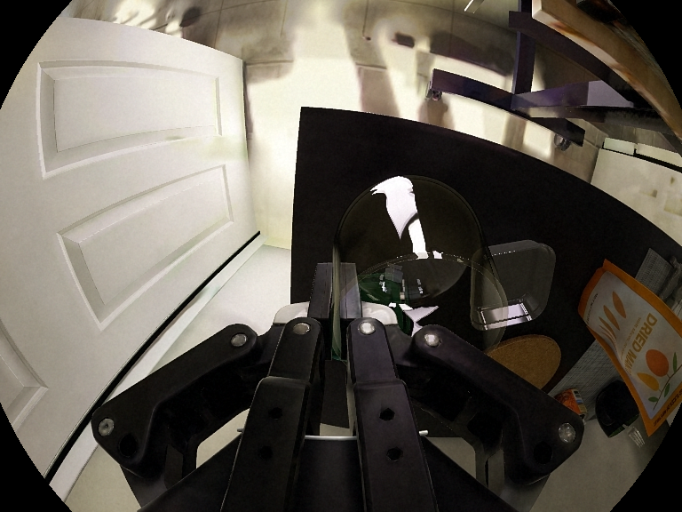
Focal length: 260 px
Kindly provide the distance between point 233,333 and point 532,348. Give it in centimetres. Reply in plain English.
From point 233,333 to point 532,348 it is 34.7 cm.

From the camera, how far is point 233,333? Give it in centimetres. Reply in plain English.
Seen from the camera, point 233,333 lies at a depth of 6.8 cm.

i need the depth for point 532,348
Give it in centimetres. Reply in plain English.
The photo places point 532,348 at a depth of 25.0 cm.

